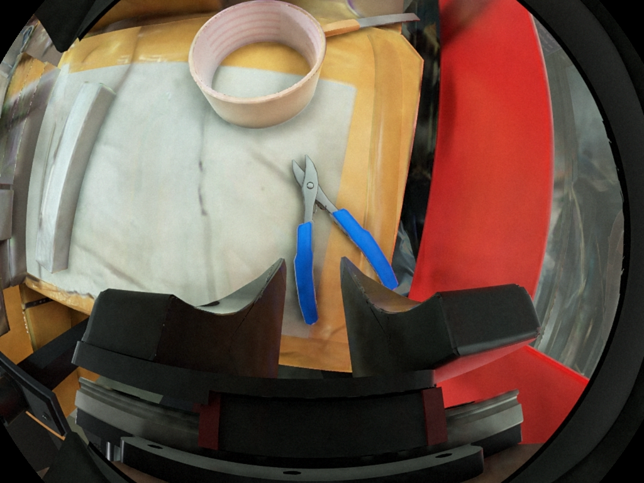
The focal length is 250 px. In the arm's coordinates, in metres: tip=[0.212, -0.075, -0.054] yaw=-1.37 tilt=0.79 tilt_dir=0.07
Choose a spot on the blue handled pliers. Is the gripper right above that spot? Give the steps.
Blue handled pliers: pixel (377, 256)
Spot straight below the gripper: (306, 247)
Error right in the picture ~ 0.052 m
Error up in the picture ~ -0.009 m
Picture right, in the arm's axes = (cos(yaw), sin(yaw)) = (cos(-1.37), sin(-1.37)) = (0.199, -0.980)
Picture up, in the arm's axes = (-sin(yaw), cos(yaw)) = (0.980, 0.199)
Move = error right * picture right + error up * picture up = 0.052 * (0.199, -0.980) + (-0.009) * (0.980, 0.199) = (0.002, -0.053) m
Target = tip + move = (0.212, -0.075) + (0.002, -0.053) = (0.214, -0.128) m
Length of the move = sqrt(0.002**2 + (-0.053)**2) = 0.053 m
Lined up (within 0.02 m)? 0.053 >= 0.02, so no
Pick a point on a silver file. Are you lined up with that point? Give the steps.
Silver file: pixel (327, 29)
Spot straight below the gripper: (306, 247)
Error right in the picture ~ 0.016 m
Error up in the picture ~ 0.176 m
Picture right, in the arm's axes = (cos(yaw), sin(yaw)) = (cos(-1.37), sin(-1.37)) = (0.199, -0.980)
Picture up, in the arm's axes = (-sin(yaw), cos(yaw)) = (0.980, 0.199)
Move = error right * picture right + error up * picture up = 0.016 * (0.199, -0.980) + 0.176 * (0.980, 0.199) = (0.176, 0.019) m
Target = tip + move = (0.212, -0.075) + (0.176, 0.019) = (0.388, -0.056) m
Length of the move = sqrt(0.176**2 + 0.019**2) = 0.177 m
Lined up (within 0.02 m)? 0.177 >= 0.02, so no
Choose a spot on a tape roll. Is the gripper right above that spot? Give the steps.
Tape roll: pixel (249, 28)
Spot straight below the gripper: (306, 247)
Error right in the picture ~ -0.045 m
Error up in the picture ~ 0.170 m
Picture right, in the arm's axes = (cos(yaw), sin(yaw)) = (cos(-1.37), sin(-1.37)) = (0.199, -0.980)
Picture up, in the arm's axes = (-sin(yaw), cos(yaw)) = (0.980, 0.199)
Move = error right * picture right + error up * picture up = -0.045 * (0.199, -0.980) + 0.170 * (0.980, 0.199) = (0.158, 0.078) m
Target = tip + move = (0.212, -0.075) + (0.158, 0.078) = (0.370, 0.003) m
Length of the move = sqrt(0.158**2 + 0.078**2) = 0.176 m
Lined up (within 0.02 m)? 0.176 >= 0.02, so no
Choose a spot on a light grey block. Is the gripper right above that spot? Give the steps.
Light grey block: pixel (92, 94)
Spot straight below the gripper: (306, 247)
Error right in the picture ~ -0.180 m
Error up in the picture ~ 0.133 m
Picture right, in the arm's axes = (cos(yaw), sin(yaw)) = (cos(-1.37), sin(-1.37)) = (0.199, -0.980)
Picture up, in the arm's axes = (-sin(yaw), cos(yaw)) = (0.980, 0.199)
Move = error right * picture right + error up * picture up = -0.180 * (0.199, -0.980) + 0.133 * (0.980, 0.199) = (0.095, 0.203) m
Target = tip + move = (0.212, -0.075) + (0.095, 0.203) = (0.307, 0.128) m
Length of the move = sqrt(0.095**2 + 0.203**2) = 0.224 m
Lined up (within 0.02 m)? 0.224 >= 0.02, so no
